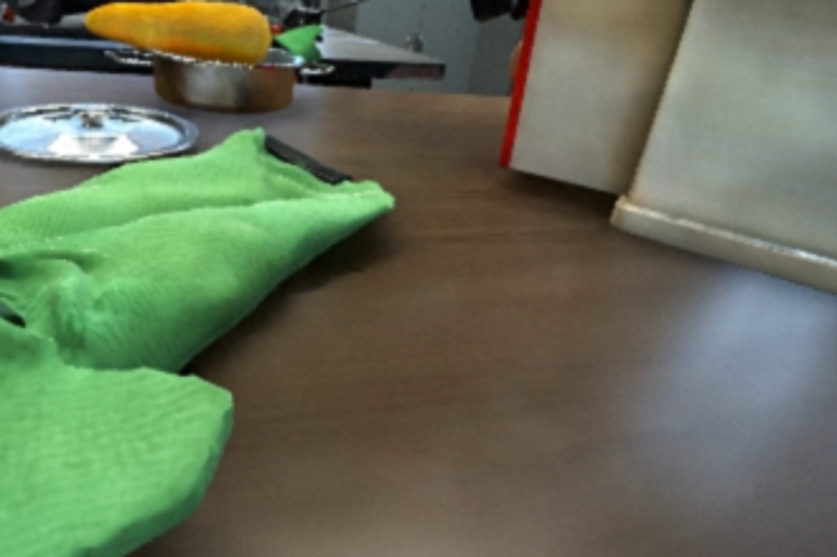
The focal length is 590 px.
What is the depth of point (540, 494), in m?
0.11
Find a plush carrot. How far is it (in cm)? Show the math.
Location: (179, 24)
Edges: (85, 20), (312, 41)
Size in pixels = √((312 - 85)² + (41 - 20)²) = 228 px
True size ≈ 14.6 cm
Distance from the camera = focal length · true size / size in pixels = 590 · 14.6 / 228 = 37.8 cm
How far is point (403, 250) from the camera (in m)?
0.21
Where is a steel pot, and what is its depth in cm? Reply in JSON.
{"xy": [197, 92], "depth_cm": 34.4}
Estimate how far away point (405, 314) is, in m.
0.17
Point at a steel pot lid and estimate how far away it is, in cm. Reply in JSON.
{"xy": [108, 133], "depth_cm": 27.5}
